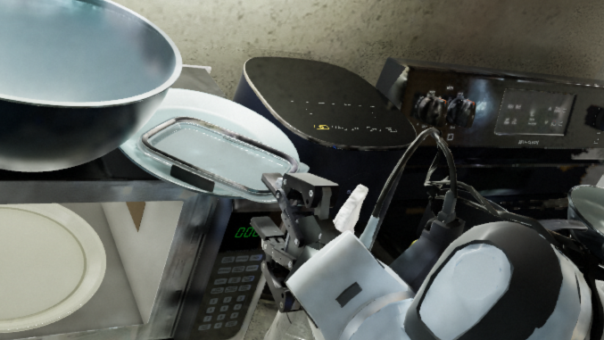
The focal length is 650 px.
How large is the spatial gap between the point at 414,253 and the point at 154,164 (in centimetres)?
30.8

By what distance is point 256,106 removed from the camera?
948mm

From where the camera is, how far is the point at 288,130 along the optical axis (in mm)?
897

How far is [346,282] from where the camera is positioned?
48.6cm

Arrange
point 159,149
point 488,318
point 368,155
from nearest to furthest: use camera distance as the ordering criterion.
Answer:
point 488,318 < point 159,149 < point 368,155

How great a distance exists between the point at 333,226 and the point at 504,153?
864 mm

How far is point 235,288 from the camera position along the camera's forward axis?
81.6 cm

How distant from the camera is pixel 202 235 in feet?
2.587

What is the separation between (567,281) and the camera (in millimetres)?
428

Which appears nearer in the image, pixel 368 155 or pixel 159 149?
pixel 159 149

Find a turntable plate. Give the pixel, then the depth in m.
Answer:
[51,268], 0.857 m

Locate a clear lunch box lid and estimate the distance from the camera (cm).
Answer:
(198, 136), 78.4 cm

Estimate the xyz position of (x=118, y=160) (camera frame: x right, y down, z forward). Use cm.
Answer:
(-20.3, -1.1, 71.1)

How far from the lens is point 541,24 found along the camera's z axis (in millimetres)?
1391

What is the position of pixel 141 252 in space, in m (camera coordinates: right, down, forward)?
(-0.213, 0.109, 0.861)

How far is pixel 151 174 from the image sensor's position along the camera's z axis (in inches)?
26.65

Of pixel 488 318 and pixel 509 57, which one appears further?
pixel 509 57

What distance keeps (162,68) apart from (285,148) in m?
0.199

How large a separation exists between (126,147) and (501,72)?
847 millimetres
